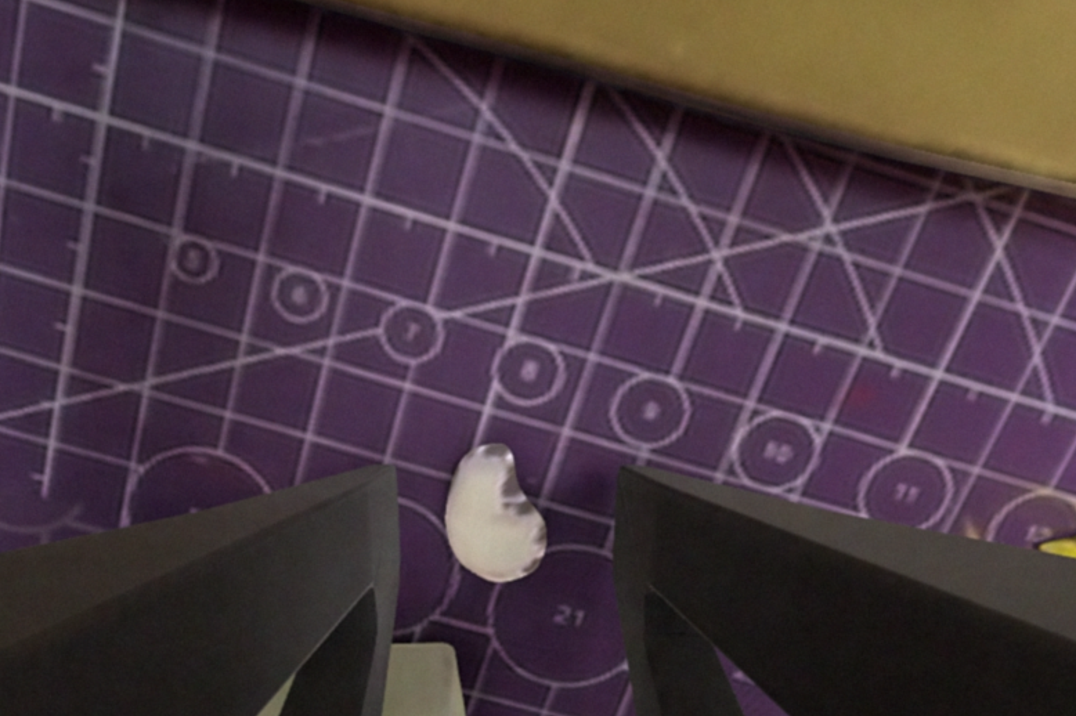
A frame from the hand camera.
Operator: Looking at the small pale clay scrap at x=483, y=488, how wide is it (cm)?
Robot: 1.1 cm.
Operator: Camera-to-small pale clay scrap at x=483, y=488 range (cm)?
Robot: 7.7 cm.
